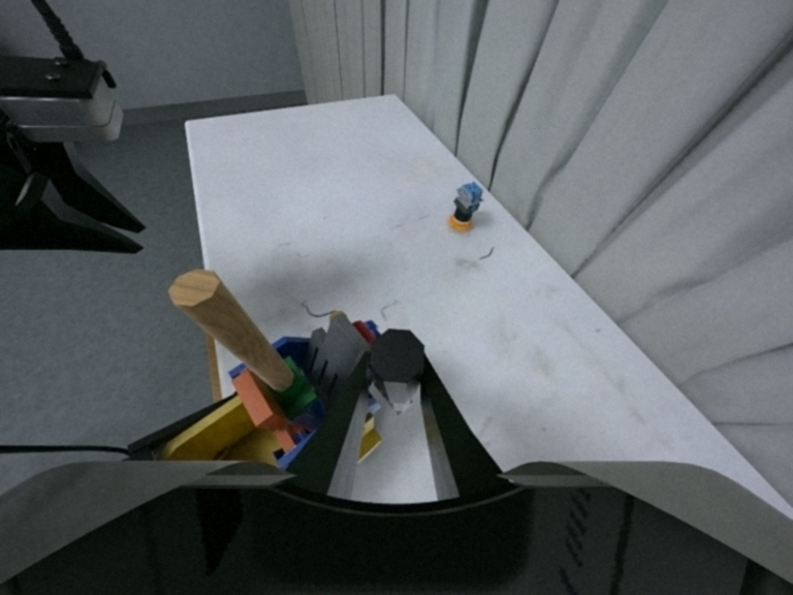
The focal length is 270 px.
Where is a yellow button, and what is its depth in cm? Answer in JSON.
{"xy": [472, 200], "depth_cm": 43.6}
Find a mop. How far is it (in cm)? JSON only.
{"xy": [278, 373], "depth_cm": 12.8}
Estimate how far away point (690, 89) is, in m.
0.27
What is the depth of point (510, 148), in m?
0.49
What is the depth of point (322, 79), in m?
1.39
